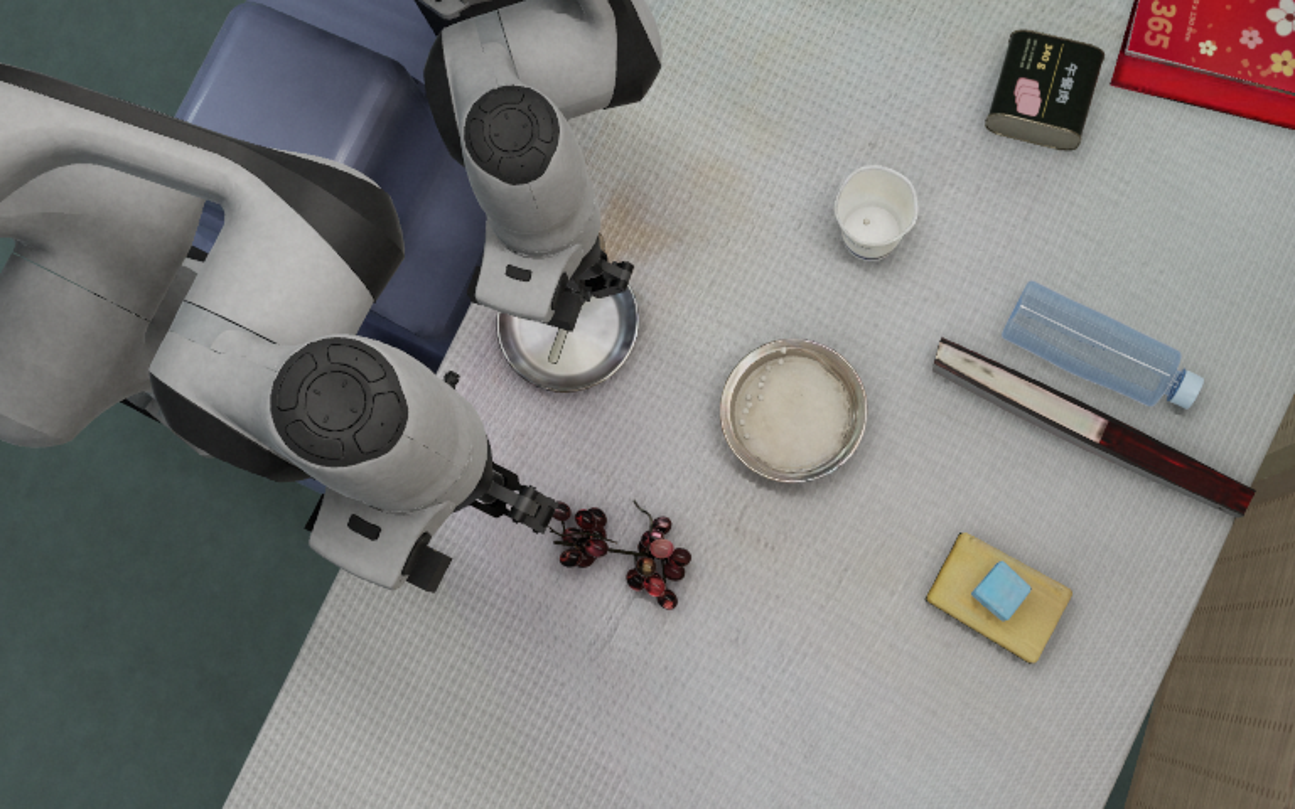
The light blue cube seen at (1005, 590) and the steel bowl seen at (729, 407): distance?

0.3 m.

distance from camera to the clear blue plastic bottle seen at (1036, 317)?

1.3 m.

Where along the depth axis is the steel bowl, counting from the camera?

1.4 m.

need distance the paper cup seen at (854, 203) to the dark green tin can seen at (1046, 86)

0.2 m.

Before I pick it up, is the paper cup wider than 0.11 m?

No.

